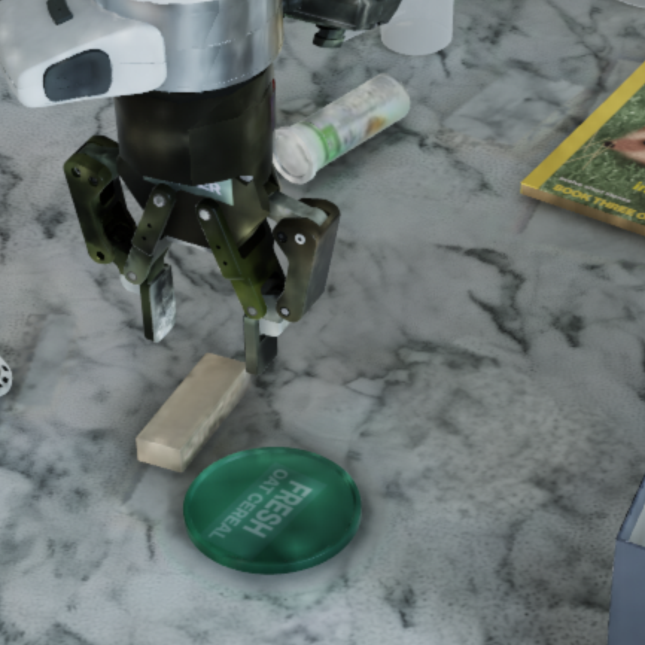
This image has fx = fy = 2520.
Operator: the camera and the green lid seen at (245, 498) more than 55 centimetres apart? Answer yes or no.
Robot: yes
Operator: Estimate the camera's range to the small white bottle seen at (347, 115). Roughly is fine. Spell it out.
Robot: one hundred forty-three centimetres
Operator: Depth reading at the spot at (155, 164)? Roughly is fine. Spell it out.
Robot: one hundred fifteen centimetres
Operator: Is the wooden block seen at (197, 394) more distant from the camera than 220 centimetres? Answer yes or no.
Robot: no
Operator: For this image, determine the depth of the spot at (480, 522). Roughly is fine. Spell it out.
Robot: one hundred twenty centimetres
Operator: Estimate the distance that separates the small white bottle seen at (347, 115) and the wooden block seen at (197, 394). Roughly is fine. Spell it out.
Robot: twenty-four centimetres
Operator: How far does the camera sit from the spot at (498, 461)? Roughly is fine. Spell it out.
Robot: one hundred twenty-three centimetres
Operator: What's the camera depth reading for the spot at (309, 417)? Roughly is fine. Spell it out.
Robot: one hundred twenty-six centimetres
